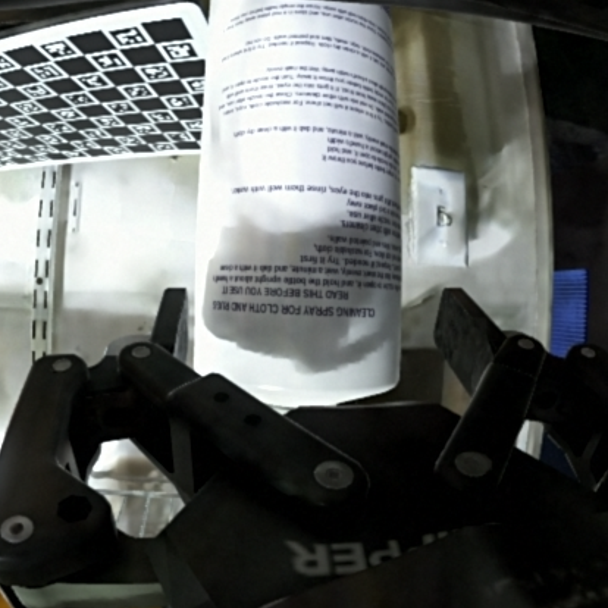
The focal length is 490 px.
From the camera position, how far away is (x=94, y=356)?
49.1cm

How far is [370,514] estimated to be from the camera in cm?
7.6

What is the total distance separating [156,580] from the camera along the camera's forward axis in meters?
0.07

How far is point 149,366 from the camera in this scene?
0.10 meters

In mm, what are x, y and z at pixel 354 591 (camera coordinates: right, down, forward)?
(6, 28, 42)

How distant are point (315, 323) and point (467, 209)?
1.585 ft

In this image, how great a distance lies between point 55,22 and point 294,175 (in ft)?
0.48

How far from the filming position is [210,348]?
0.544 ft

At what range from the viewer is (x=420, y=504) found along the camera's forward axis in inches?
3.07

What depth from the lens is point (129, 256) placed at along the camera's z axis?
0.50m

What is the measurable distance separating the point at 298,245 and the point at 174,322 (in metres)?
0.05

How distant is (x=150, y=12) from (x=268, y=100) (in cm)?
8.4

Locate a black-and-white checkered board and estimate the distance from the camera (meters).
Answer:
[97, 62], 0.220 meters

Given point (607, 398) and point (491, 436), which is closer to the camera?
point (491, 436)

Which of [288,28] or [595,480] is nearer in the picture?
[595,480]

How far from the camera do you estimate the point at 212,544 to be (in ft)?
0.23

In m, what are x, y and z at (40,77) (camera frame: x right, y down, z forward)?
(-0.145, -0.128, 0.227)

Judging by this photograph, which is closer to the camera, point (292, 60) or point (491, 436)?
point (491, 436)
